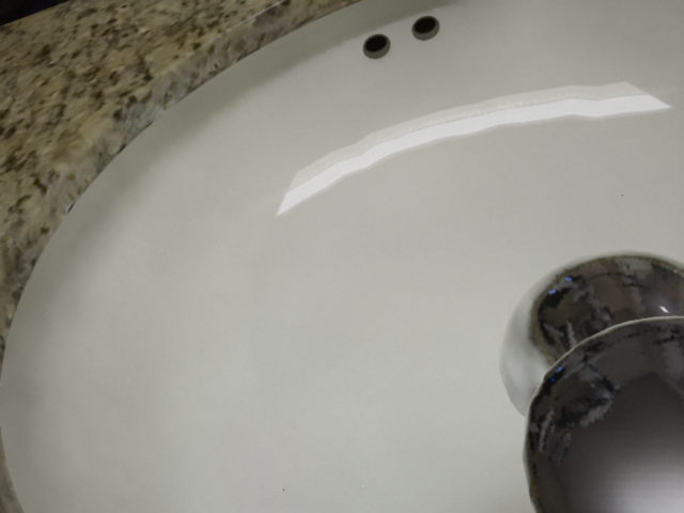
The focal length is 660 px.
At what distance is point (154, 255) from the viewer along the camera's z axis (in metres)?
0.38

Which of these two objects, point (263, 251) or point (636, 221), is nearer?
point (636, 221)

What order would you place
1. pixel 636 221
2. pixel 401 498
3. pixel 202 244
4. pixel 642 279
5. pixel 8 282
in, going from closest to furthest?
1. pixel 642 279
2. pixel 8 282
3. pixel 401 498
4. pixel 636 221
5. pixel 202 244

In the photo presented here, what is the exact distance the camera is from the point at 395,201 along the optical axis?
1.329ft

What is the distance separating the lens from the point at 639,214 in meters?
0.37

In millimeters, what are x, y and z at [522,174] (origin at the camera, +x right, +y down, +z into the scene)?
(107, -49, 394)

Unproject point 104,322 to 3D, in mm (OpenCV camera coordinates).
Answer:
(-128, 35, 356)

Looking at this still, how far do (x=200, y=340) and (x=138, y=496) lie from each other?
0.09 m

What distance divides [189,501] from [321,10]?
0.27 meters

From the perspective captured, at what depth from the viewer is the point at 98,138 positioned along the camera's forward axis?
1.110 ft

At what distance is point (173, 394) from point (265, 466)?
63mm

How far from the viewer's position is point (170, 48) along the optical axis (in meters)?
0.36

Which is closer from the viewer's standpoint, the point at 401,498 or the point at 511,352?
the point at 511,352

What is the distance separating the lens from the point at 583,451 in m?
0.04

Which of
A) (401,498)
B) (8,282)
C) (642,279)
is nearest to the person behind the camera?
(642,279)

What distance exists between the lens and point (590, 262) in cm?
12.1

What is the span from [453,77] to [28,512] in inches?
12.72

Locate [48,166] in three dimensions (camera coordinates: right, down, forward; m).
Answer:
(-0.145, -0.045, 0.327)

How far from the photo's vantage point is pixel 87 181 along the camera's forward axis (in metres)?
0.34

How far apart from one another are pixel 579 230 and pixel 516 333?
271 mm

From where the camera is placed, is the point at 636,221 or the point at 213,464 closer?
the point at 213,464

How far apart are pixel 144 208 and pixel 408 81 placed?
0.585ft

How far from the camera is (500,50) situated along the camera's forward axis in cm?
40.1
